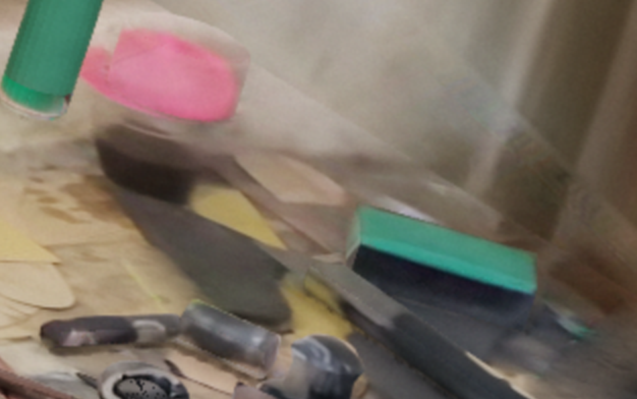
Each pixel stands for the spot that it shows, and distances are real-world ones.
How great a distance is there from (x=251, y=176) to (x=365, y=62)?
0.21 m

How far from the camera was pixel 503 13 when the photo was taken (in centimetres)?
248.7

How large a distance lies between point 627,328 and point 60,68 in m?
0.36

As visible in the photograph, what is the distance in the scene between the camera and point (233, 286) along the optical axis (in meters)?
2.19

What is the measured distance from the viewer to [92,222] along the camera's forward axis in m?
2.22

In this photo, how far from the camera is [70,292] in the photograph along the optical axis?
2.10 metres

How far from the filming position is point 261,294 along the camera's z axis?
219.3 cm

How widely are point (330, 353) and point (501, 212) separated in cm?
50.6

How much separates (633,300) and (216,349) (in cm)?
40.0

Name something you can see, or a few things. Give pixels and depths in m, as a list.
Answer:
- teal box (493,271): 2.269 m
- dark rounded knob (328,383): 2.003 m
- green glue bottle (41,47): 2.338 m
- grey file (357,292): 2.190 m

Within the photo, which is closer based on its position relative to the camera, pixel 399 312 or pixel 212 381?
pixel 212 381

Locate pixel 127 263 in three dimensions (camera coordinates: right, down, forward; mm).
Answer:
(-104, 35, 2172)

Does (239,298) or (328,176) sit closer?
(239,298)

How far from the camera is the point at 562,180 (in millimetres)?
2459

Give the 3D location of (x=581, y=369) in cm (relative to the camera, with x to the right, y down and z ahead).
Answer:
(14.7, 9.5, 223.7)

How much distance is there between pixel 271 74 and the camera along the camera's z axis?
8.494 ft

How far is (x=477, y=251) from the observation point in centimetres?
229.5
